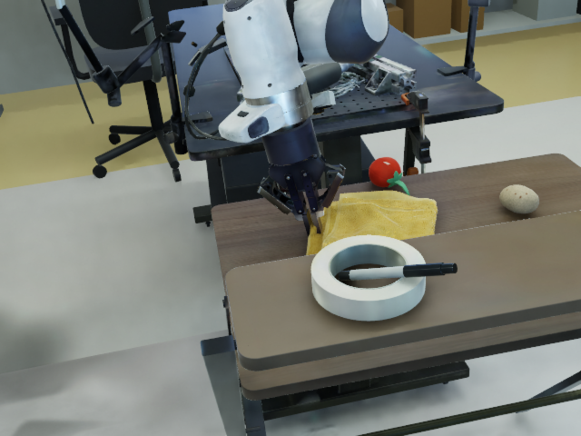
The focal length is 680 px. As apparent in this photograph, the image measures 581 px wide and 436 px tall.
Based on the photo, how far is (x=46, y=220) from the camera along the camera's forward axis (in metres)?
2.653

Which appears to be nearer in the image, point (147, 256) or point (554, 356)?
point (554, 356)

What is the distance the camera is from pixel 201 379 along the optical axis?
5.907 ft

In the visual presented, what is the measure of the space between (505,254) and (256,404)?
0.542m

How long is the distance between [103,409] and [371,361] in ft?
3.816

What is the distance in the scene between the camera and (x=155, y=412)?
1709 millimetres

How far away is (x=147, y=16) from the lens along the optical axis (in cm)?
254.1

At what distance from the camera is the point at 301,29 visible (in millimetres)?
899

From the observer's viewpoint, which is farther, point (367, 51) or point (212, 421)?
point (212, 421)

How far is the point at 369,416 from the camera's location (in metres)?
1.638

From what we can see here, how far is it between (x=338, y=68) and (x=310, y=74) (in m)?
0.061

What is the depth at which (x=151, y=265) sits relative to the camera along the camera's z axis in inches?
90.72

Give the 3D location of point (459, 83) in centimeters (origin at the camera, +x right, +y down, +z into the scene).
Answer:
(34.2, -27.2, 136.9)

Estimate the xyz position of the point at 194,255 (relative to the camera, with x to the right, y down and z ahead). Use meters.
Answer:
(-0.330, 0.130, 2.336)

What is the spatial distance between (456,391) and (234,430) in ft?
2.750

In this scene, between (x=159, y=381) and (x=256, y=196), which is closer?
(x=159, y=381)

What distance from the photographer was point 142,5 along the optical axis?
252.4 cm
